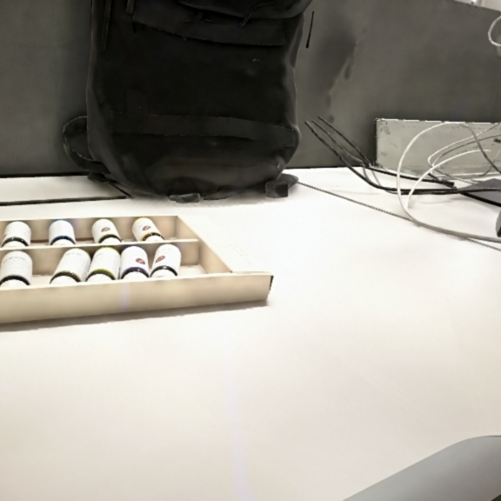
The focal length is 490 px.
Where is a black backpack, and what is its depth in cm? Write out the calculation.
Position in the image: (216, 104)
Opposite edges: (86, 101), (296, 101)
Apparent size = 296 − 86 = 210 px
True size ≈ 34.5 cm
Distance = focal length × true size / apparent size = 490 × 34.5 / 210 = 80.5 cm
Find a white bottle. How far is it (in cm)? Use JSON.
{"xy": [76, 263], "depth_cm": 39.4}
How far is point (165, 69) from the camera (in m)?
0.717
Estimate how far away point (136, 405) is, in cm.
27.3
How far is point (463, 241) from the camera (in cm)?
63.7
